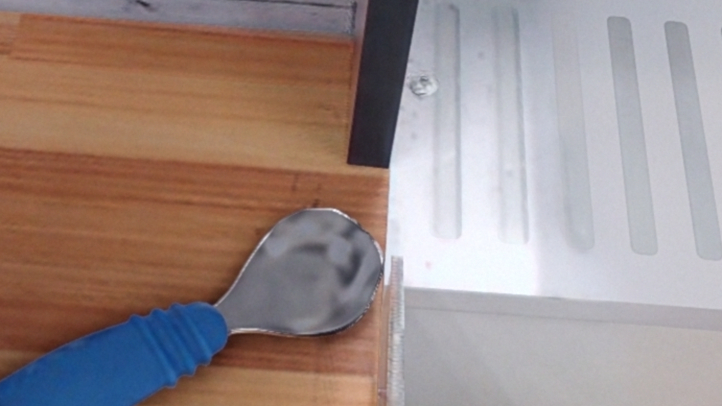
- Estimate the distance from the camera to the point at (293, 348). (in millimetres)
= 276
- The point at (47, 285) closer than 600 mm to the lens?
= yes
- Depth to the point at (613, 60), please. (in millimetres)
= 334
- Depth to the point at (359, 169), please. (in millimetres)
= 306
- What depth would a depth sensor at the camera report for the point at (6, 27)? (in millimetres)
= 322
